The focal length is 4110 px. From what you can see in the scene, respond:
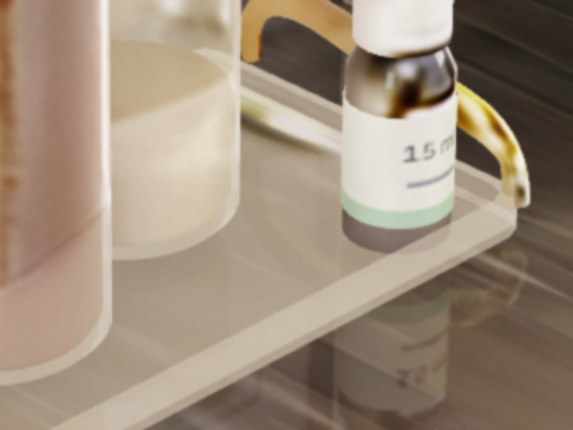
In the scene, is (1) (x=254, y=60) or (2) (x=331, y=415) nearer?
(2) (x=331, y=415)

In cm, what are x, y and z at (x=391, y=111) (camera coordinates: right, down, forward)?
(2.4, -2.4, 94.6)

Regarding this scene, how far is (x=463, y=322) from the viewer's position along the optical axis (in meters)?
0.94

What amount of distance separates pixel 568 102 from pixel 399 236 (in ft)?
0.32

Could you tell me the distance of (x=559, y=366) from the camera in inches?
36.54

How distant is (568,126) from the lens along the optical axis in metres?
1.03

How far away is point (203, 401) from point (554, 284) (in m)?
0.10

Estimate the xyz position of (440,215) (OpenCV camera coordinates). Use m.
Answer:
(0.036, 0.000, 0.964)

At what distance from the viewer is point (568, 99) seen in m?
1.04

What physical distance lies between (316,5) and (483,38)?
0.09 metres

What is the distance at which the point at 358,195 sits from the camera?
960mm

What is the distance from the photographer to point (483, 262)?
96.8cm

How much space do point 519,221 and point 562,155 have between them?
0.117ft

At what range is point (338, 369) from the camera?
926 millimetres

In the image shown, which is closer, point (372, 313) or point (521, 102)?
point (372, 313)

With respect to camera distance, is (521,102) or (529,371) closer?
(529,371)

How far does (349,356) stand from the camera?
0.93 meters
